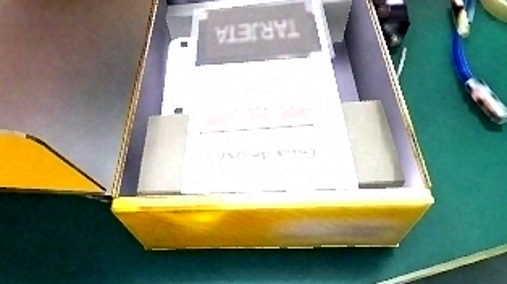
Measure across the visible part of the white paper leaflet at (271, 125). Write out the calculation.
True size ~ 10.0 cm
Edge pixels: (187, 128), (345, 123)
Size in the image = sqrt((345 - 187)**2 + (128 - 123)**2) = 158 px
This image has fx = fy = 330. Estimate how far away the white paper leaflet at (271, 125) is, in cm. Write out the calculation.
Distance from the camera = focal length * true size / size in the image = 330 * 10.0 / 158 = 20.9 cm
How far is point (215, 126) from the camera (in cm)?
21.3
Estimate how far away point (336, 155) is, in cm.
19.5
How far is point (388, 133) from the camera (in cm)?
20.1
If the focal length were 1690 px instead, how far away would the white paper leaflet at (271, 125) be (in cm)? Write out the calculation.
Distance from the camera = focal length * true size / size in the image = 1690 * 10.0 / 158 = 107.0 cm
